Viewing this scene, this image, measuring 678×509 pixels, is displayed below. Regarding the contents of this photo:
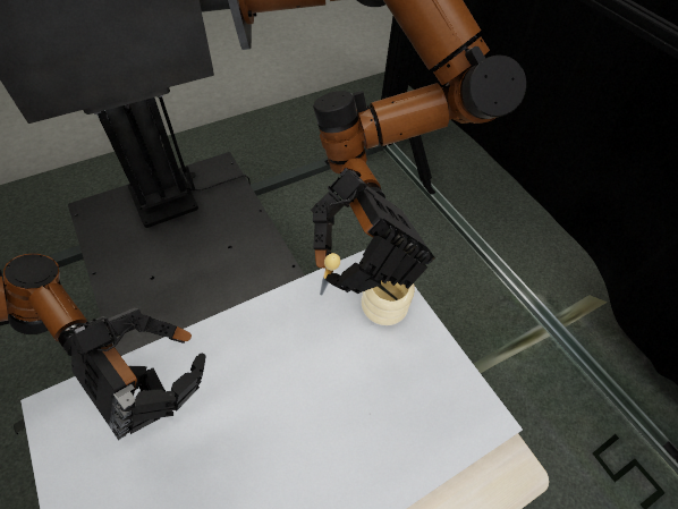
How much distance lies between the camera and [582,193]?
1805 millimetres

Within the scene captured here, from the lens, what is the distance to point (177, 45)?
80.8 centimetres

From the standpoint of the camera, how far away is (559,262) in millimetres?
1881

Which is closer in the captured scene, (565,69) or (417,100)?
(417,100)

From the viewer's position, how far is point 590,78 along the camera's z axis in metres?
1.569

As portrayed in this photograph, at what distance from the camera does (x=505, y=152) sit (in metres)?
2.122

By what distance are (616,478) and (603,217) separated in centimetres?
94.4

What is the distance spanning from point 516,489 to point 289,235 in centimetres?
130.2

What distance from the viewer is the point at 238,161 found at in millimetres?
2134

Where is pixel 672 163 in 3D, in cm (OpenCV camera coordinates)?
(107.0, -29.1, 142.3)

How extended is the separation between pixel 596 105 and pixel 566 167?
0.293 m

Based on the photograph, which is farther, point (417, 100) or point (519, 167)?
point (519, 167)

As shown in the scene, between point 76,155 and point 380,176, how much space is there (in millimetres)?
1429

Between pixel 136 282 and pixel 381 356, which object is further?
pixel 136 282

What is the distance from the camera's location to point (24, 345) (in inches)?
62.12

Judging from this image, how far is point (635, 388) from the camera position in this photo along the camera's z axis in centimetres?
158.3

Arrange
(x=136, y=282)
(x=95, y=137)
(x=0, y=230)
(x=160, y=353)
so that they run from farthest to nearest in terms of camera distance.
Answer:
(x=95, y=137), (x=0, y=230), (x=136, y=282), (x=160, y=353)

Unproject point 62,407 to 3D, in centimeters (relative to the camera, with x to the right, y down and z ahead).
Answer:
(-51.5, 28.6, 85.4)

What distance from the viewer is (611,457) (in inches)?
57.01

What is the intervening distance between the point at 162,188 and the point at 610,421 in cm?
164.0

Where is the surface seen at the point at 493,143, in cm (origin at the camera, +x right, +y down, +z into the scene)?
(75.2, -54.0, 216.8)

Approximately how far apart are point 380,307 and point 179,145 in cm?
165.4

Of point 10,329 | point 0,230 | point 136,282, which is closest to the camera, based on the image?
point 136,282
